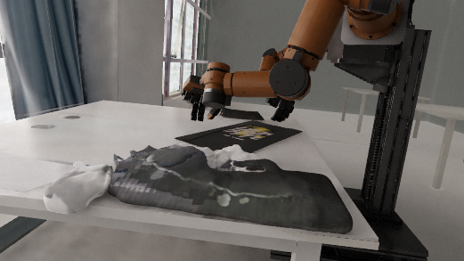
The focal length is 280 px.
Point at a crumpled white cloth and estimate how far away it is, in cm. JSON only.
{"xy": [85, 189], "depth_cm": 55.1}
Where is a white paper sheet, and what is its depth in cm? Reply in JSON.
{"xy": [32, 177], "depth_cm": 65.9}
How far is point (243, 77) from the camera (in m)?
0.873
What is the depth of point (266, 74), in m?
0.855
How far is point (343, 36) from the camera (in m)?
1.006
